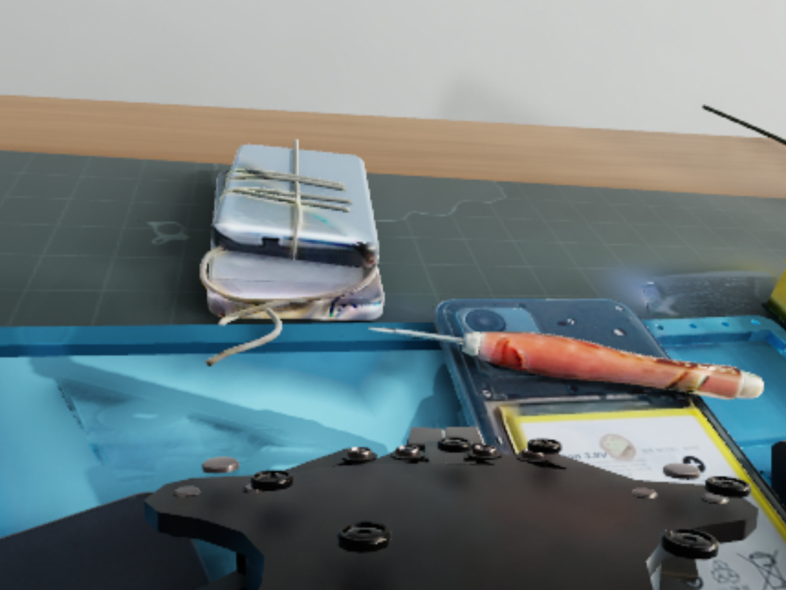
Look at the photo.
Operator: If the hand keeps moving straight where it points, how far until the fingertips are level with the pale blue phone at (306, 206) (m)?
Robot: 0.100 m
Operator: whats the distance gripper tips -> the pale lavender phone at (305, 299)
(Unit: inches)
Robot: 3.2 in
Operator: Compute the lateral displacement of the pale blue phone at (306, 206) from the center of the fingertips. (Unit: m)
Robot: 0.053 m to the left
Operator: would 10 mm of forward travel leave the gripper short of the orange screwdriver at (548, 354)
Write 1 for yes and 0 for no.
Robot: 1
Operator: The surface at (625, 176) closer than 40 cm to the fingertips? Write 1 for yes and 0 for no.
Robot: 1
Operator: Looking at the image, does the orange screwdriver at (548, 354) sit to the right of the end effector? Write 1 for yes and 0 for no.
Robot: 1
